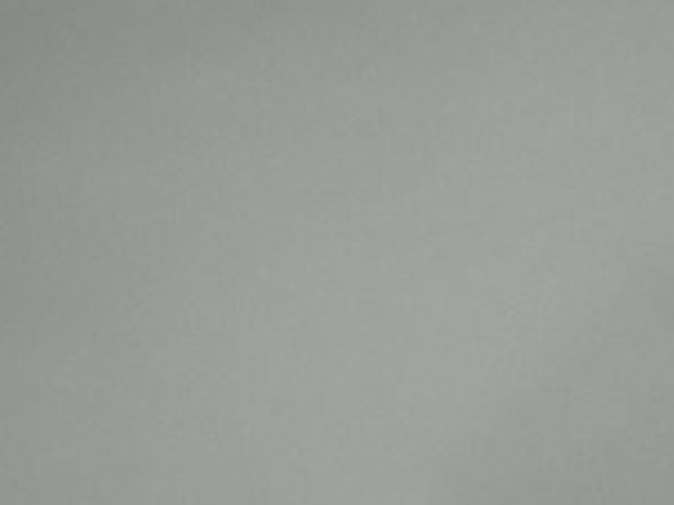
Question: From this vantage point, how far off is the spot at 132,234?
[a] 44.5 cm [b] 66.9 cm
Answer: [b]

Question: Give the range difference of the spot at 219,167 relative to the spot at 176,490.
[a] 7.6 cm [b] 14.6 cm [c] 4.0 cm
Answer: [b]

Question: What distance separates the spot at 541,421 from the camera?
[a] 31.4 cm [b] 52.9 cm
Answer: [b]

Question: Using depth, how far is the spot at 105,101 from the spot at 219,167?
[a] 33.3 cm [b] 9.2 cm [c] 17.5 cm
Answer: [b]

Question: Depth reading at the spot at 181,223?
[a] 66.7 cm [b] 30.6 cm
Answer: [a]

